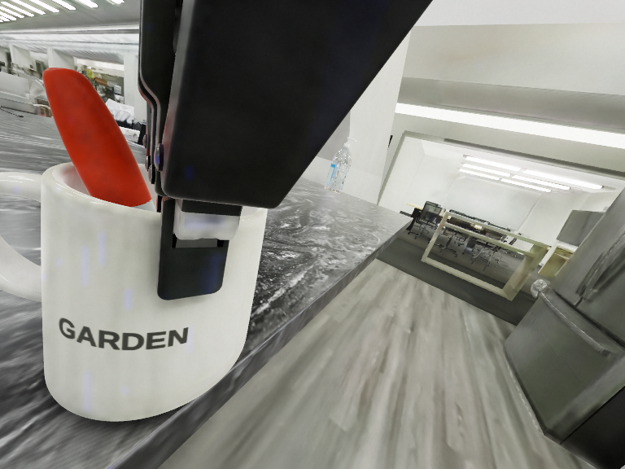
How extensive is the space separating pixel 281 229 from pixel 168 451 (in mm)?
317

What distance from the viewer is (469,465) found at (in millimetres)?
1004

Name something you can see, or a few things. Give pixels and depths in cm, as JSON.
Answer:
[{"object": "clear plastic bottle", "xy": [342, 164], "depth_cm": 114.8}]

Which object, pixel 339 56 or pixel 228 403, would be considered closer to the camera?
pixel 339 56

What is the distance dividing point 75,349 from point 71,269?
0.114 feet

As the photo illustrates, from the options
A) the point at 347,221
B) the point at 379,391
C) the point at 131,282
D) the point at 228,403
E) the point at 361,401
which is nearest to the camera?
the point at 131,282

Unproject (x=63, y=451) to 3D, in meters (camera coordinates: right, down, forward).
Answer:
(-0.104, 0.090, 0.087)

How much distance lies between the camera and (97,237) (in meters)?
0.07

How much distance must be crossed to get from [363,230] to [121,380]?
1.784 feet

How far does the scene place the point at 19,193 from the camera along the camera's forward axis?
8.8 cm

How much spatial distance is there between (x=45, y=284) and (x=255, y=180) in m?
0.10

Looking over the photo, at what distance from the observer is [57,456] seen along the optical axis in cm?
8.6

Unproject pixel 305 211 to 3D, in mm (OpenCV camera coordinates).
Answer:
(-20, -66, 593)

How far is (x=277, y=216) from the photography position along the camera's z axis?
0.47 m

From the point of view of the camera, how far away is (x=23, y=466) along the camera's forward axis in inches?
3.19

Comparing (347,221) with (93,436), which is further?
(347,221)

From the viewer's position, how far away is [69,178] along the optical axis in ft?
0.29

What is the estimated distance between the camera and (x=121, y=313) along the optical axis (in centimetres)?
7.7
